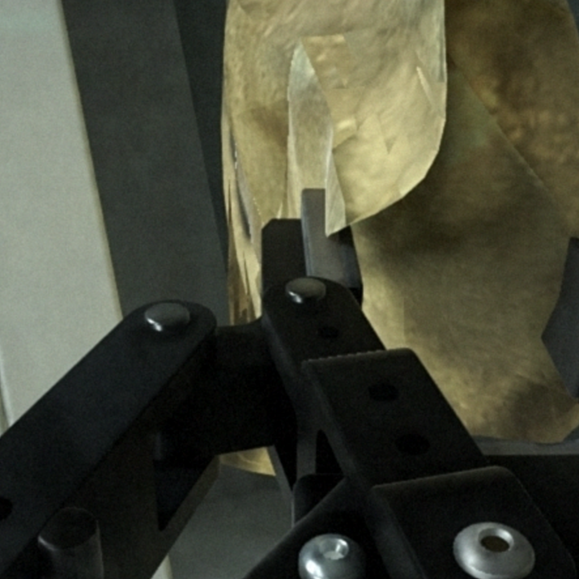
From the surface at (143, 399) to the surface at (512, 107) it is 0.078 m.
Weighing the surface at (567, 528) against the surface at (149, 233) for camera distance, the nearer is the surface at (567, 528).
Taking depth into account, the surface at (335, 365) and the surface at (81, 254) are 0.168 m apart.
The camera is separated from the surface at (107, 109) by 0.659 m.
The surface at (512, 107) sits 0.144 m from the camera.
